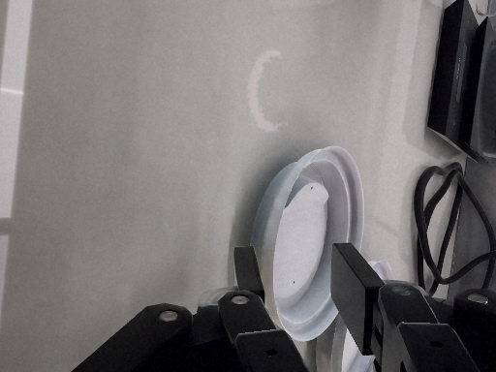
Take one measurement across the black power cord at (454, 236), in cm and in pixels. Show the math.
Actual size ~ 12.3 cm
Edges: (451, 162), (457, 279)
Apparent size = sqrt((457 - 451)**2 + (279 - 162)**2) = 117 px
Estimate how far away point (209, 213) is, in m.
0.179
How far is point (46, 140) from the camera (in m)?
0.121
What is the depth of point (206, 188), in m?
0.175
